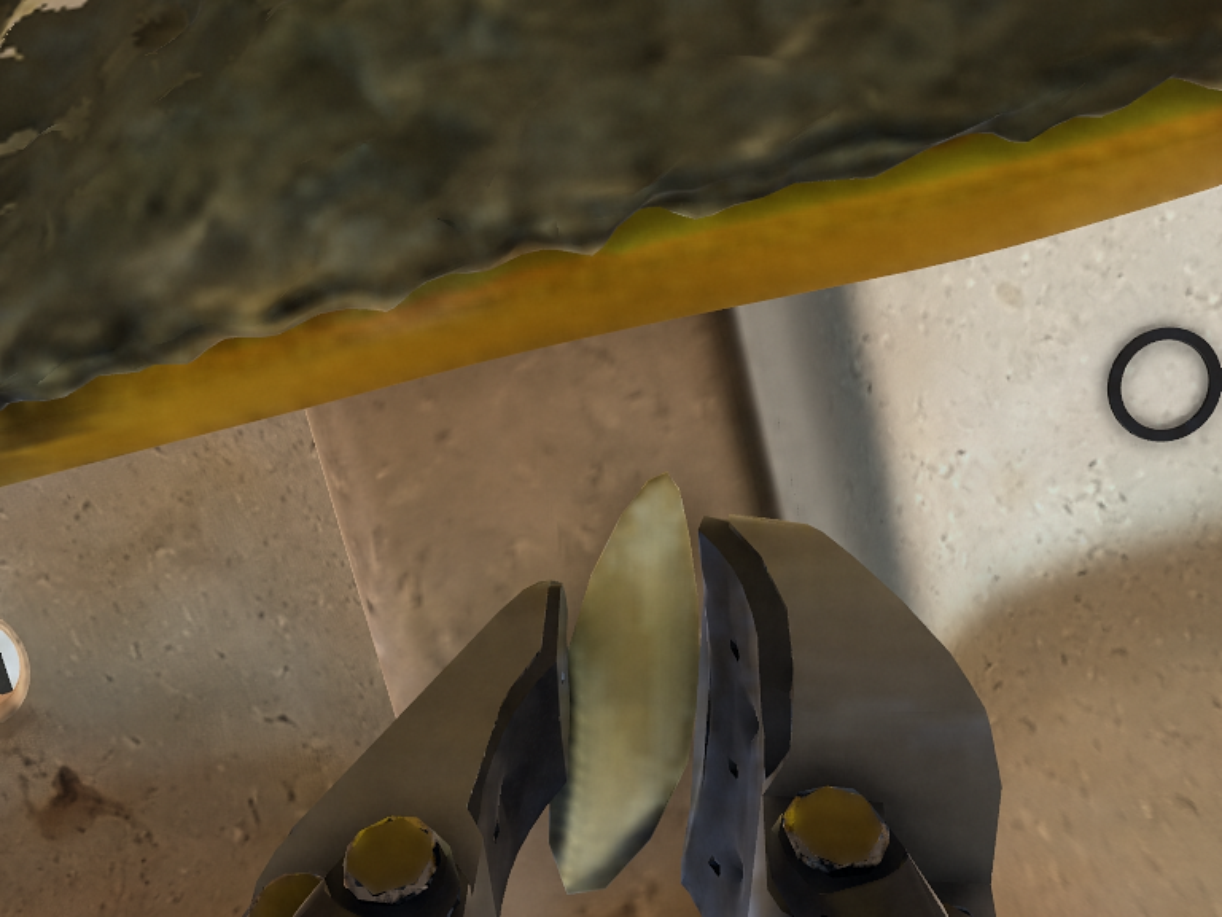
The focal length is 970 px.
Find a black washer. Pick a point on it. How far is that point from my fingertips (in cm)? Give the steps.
Where the fingertips would meet: at (628, 604), depth ≈ 13.1 cm
Black washer: at (1202, 351), depth ≈ 41.8 cm
Forward = object depth - fingertip depth = 41.8 - 13.1 = 28.7 cm
Right of the fingertips ≈ 25.2 cm
Down from the fingertips ≈ -6.6 cm
Straight-line distance = √(forward² + right² + down²) = √(28.7² + 25.2² + (-6.6)²) = 38.8 cm
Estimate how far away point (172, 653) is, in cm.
44.5
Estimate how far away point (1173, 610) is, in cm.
43.5
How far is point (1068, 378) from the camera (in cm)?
42.2
